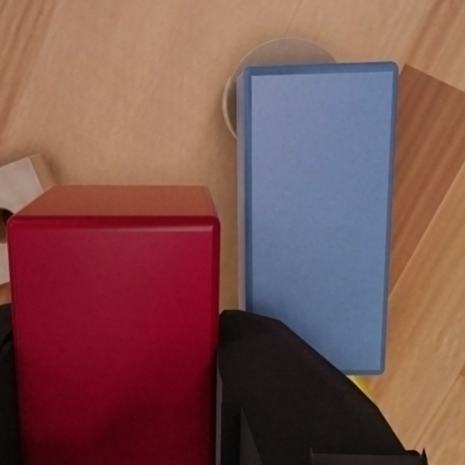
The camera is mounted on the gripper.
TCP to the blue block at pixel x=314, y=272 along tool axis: 1.1 centimetres
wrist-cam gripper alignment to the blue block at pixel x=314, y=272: right by 3.4 centimetres, up by 1.4 centimetres
